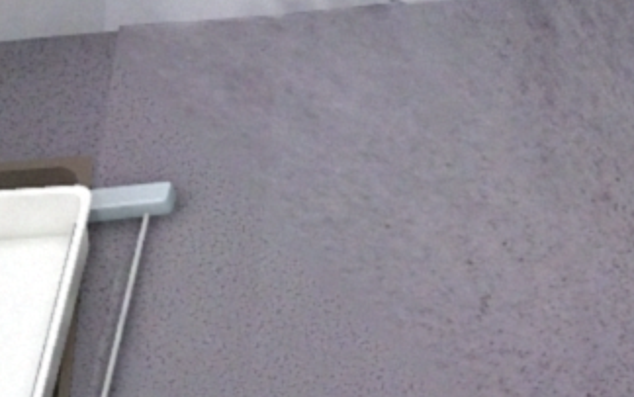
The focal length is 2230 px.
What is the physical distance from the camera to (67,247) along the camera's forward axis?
6.621 ft

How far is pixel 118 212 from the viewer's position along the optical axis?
2014 millimetres

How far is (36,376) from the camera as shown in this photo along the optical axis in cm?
193.1

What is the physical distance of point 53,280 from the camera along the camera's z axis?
6.567 feet

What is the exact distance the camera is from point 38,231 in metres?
2.02

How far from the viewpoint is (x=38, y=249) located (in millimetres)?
2023

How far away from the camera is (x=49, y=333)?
1.91 m

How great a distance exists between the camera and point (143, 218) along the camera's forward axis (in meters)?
2.01

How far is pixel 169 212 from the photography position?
79.34 inches
